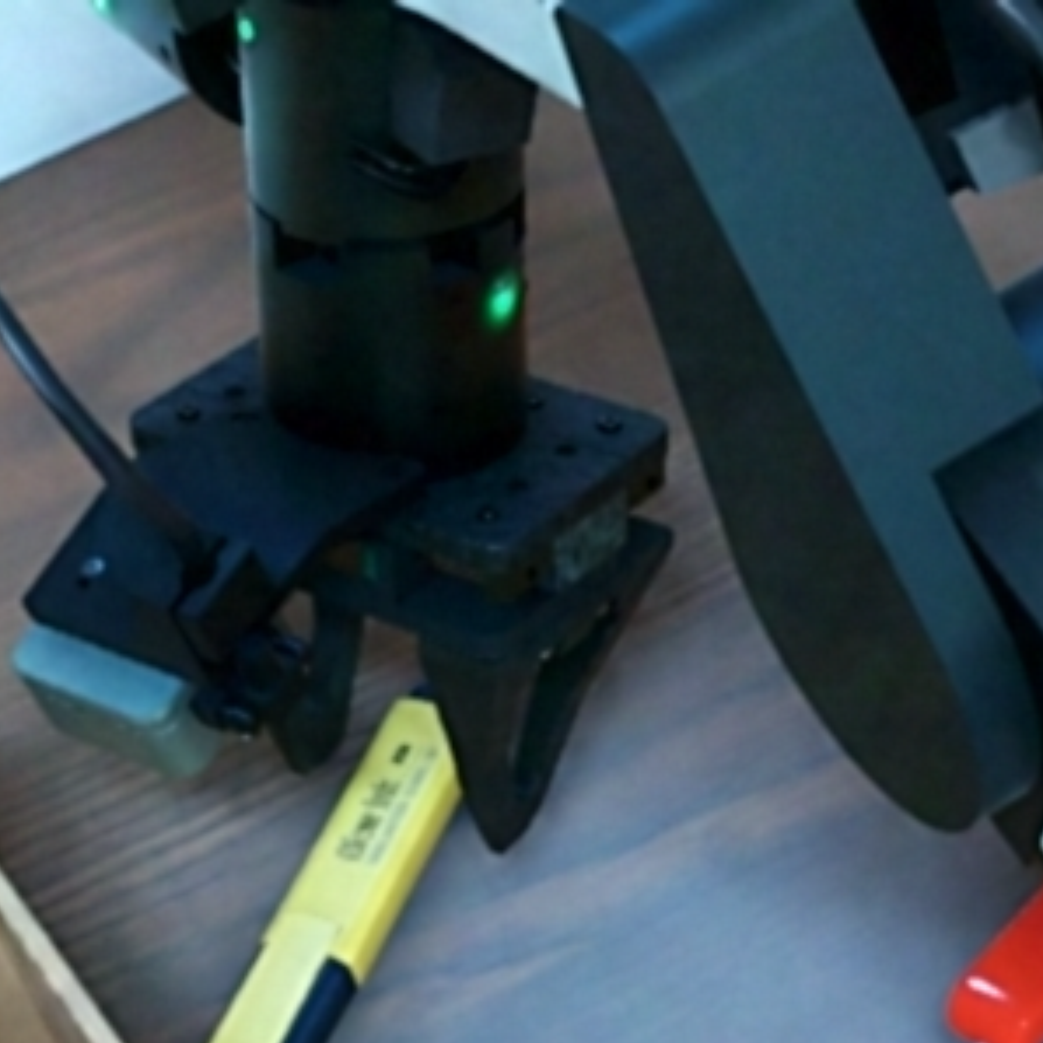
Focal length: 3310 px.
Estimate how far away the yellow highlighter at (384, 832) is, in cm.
76.9
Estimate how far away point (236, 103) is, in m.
0.703
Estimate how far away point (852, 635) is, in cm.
45.7
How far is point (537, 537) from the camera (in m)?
0.678
